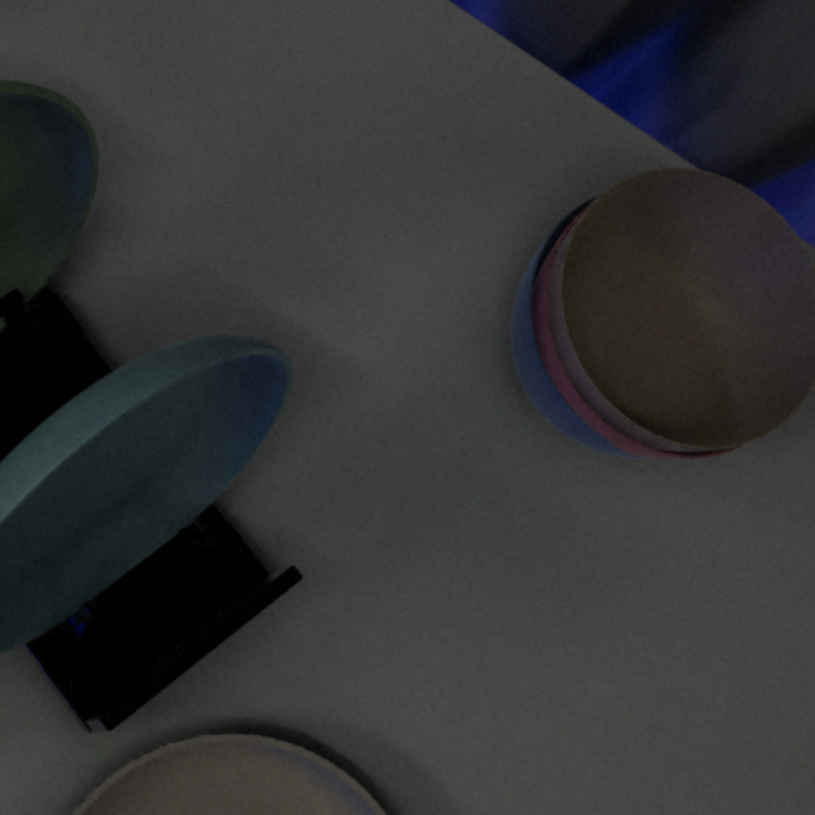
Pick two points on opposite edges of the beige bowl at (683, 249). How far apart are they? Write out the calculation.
Actual size ≈ 14.7 cm
Edges: (686, 167), (686, 451)
Apparent size = 451 - 167 = 284 px
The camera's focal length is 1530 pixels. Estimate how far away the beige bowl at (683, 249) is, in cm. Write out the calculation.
Depth = focal length × actual size / apparent size = 1530 × 14.7 / 284 = 79.2 cm
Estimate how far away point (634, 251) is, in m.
0.837
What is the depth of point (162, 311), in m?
0.819
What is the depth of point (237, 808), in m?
0.770
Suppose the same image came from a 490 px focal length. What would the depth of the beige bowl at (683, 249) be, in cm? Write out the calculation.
Depth = focal length × actual size / apparent size = 490 × 14.7 / 284 = 25.4 cm
